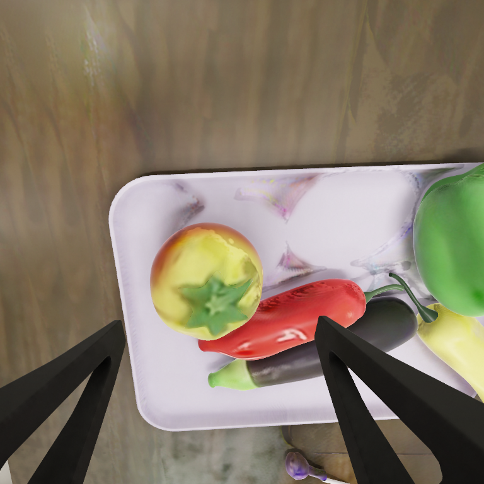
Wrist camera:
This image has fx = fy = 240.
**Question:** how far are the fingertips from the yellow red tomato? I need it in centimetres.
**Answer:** 3.4

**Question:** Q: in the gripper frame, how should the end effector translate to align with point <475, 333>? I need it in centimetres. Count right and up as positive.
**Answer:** [18.0, -4.8]

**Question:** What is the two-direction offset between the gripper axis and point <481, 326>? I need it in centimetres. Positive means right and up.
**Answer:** [19.0, -4.8]

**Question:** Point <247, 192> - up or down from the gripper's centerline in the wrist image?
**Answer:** up

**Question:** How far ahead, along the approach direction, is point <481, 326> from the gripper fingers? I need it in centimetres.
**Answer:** 4.6

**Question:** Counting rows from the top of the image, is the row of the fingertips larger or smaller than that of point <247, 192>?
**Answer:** larger

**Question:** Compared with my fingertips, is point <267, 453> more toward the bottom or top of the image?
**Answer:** bottom

